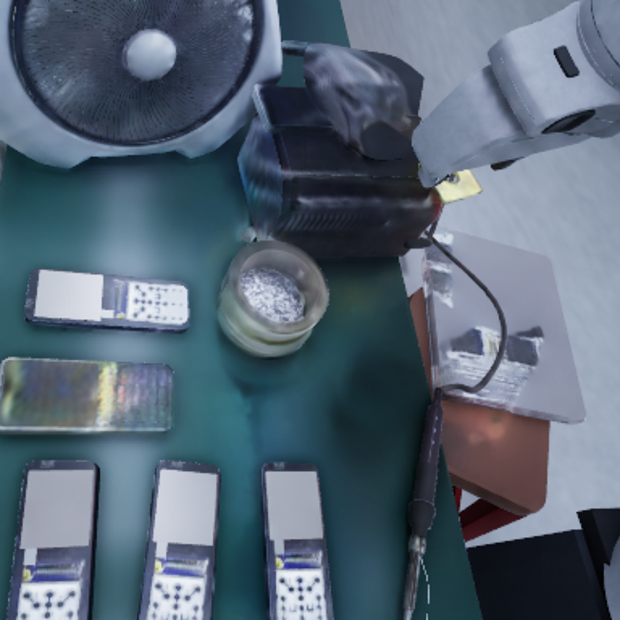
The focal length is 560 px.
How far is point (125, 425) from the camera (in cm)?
41.6
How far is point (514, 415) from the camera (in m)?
0.94
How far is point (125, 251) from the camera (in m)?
0.50
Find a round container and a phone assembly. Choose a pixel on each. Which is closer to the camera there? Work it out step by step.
Round container: at (242, 339), depth ≈ 47.7 cm
Phone assembly: at (173, 585), depth ≈ 38.0 cm
Comparison: 38.0 < 47.7
Closer: phone assembly
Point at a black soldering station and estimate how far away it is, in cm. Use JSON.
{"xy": [284, 191], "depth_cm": 47.9}
